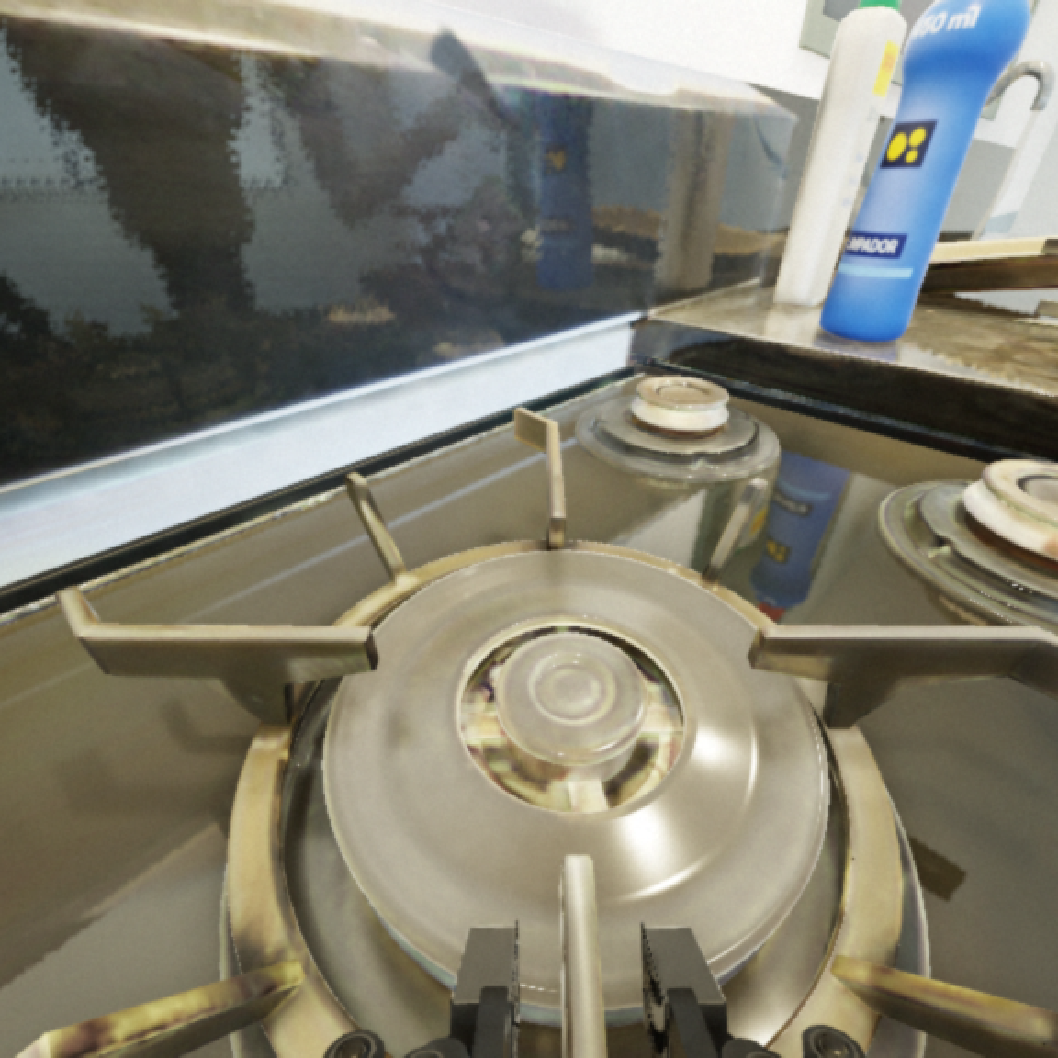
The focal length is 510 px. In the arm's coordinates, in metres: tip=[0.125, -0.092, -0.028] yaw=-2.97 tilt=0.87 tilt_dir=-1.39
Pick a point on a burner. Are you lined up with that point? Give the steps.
Burner: pixel (1009, 529)
Spot straight below the gripper: (578, 968)
Error right in the image ~ 0.211 m
Error up in the image ~ 0.165 m
Image right, in the arm's axes = (cos(yaw), sin(yaw)) = (cos(-2.97), sin(-2.97)) = (-0.985, -0.171)
Image up, in the arm's axes = (-sin(yaw), cos(yaw)) = (0.171, -0.985)
Move = error right * image right + error up * image up = 0.211 * (-0.985, -0.171) + 0.165 * (0.171, -0.985) = (-0.180, -0.199) m
New position = tip + move = (0.125, -0.092) + (-0.180, -0.199) = (-0.055, -0.291) m
Distance to move = sqrt((-0.180)**2 + (-0.199)**2) = 0.268 m
Lined up (within 0.02 m)? 0.268 >= 0.02, so no
